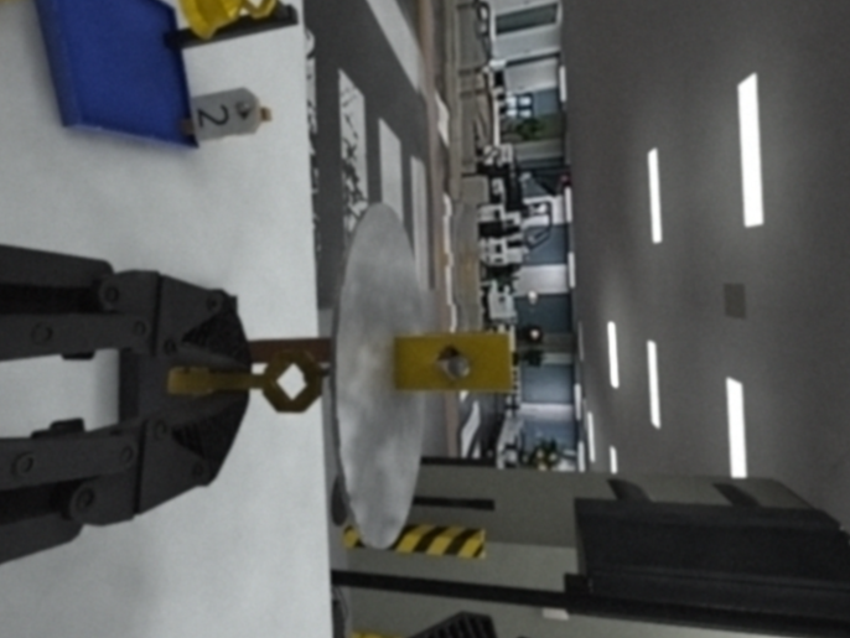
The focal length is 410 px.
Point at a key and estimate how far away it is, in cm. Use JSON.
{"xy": [210, 383], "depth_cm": 18.3}
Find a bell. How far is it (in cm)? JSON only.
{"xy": [226, 1], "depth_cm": 30.0}
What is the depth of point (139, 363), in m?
0.299
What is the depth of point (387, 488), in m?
0.201
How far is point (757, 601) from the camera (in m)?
1.156
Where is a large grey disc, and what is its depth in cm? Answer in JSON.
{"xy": [376, 419], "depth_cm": 18.9}
